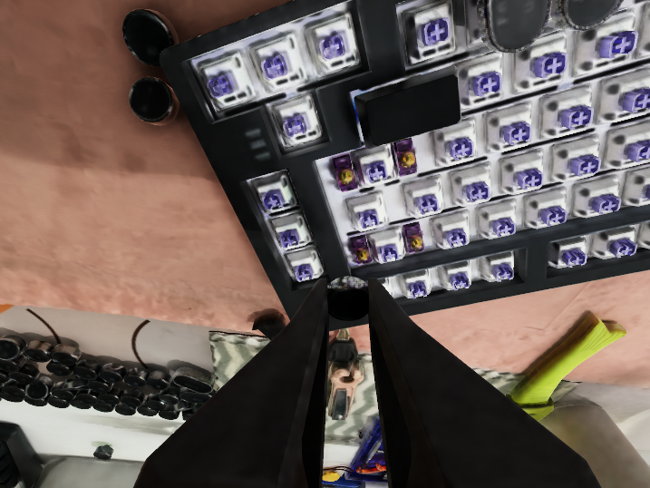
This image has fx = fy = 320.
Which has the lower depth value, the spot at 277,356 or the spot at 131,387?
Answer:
spot at 277,356
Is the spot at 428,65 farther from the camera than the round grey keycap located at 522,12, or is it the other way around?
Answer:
spot at 428,65
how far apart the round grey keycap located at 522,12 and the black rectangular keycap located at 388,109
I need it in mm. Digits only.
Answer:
42
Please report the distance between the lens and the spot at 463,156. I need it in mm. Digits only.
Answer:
118
